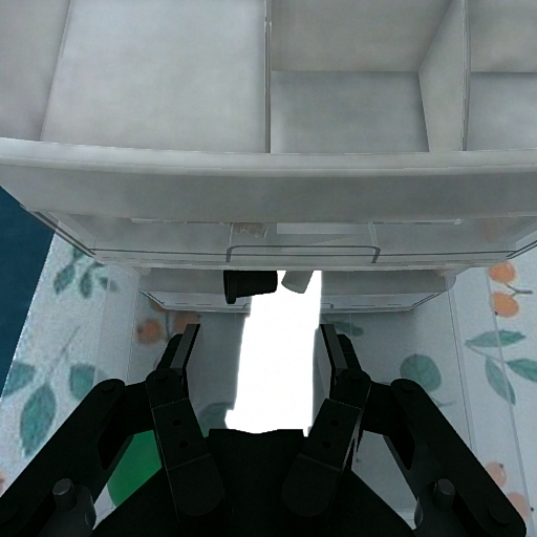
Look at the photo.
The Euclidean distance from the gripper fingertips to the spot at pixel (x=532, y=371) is 24 cm.
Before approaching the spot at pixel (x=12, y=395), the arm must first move 19 cm left and 10 cm down.
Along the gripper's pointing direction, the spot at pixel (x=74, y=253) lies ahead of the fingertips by 14 cm.
